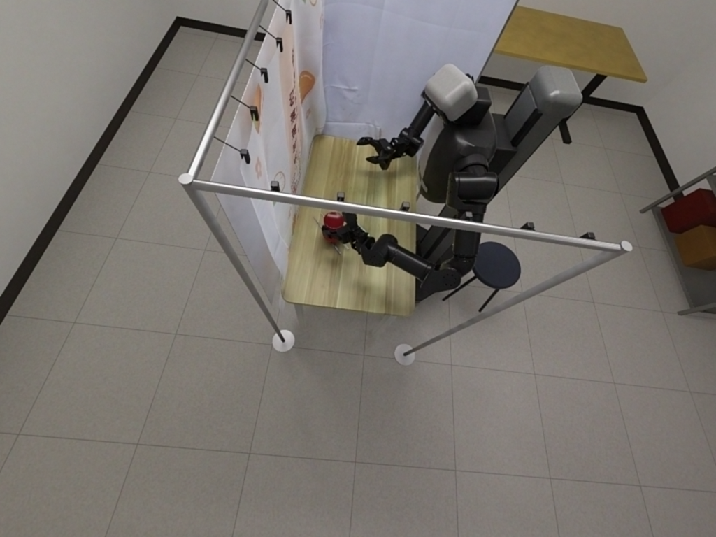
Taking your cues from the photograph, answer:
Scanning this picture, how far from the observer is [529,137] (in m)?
0.944

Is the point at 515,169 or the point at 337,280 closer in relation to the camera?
the point at 515,169

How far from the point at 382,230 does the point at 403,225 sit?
12.0cm

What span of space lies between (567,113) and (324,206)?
2.756 ft

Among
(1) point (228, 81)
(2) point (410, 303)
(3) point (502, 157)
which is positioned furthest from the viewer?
(2) point (410, 303)

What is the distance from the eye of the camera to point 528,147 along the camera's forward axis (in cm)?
98.4

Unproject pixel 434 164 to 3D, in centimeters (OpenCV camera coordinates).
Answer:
(27.1, -36.7, 103.2)

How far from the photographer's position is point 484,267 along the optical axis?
177.9cm

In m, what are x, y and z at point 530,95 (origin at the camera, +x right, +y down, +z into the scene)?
(0.532, -0.534, 0.901)

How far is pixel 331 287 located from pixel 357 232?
32.1 centimetres

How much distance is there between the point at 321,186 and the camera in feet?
5.000

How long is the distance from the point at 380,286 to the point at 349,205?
0.858m

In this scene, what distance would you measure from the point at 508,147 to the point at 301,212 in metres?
0.924

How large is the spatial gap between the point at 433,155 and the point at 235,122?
674 millimetres

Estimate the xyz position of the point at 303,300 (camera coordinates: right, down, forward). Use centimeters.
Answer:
(-23.5, 13.8, 126.8)

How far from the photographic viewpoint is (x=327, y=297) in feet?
4.220

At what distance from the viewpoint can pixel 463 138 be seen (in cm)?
91.8

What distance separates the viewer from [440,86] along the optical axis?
2.825 ft

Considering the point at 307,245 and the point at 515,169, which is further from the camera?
the point at 307,245

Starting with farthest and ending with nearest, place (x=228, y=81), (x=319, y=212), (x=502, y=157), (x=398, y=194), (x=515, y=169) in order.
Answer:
(x=398, y=194)
(x=319, y=212)
(x=515, y=169)
(x=502, y=157)
(x=228, y=81)

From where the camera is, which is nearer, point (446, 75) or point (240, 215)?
point (240, 215)

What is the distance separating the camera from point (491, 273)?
1.767 meters

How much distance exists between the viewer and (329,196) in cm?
150.6
